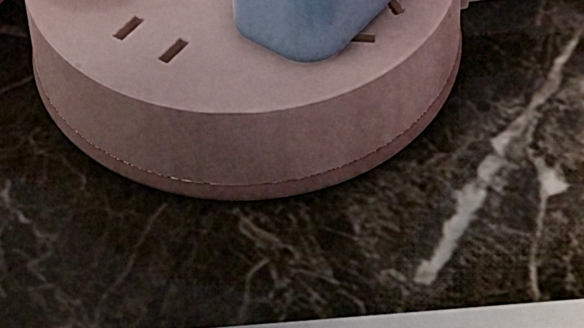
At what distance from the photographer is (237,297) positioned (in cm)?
47.7

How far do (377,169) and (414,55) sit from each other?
0.030 meters

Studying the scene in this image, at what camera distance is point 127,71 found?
0.484 m

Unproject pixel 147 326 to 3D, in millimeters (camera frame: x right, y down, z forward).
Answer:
(-31, 34, 472)

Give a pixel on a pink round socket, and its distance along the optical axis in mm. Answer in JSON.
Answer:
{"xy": [166, 68], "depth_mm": 484}

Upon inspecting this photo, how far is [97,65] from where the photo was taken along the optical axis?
1.593ft

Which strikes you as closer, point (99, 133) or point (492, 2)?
point (99, 133)

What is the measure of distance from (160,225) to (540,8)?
11.2 centimetres

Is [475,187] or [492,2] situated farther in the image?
[492,2]

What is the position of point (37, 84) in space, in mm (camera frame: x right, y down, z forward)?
(-59, -18, 518)

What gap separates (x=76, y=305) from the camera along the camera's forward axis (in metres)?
0.477

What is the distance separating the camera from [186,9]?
1.630 feet

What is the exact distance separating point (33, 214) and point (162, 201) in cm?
2.9

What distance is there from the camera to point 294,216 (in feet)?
1.615

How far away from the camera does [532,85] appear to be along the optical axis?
518mm

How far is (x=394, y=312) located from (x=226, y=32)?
0.239 ft

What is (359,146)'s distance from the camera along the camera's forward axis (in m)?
0.492
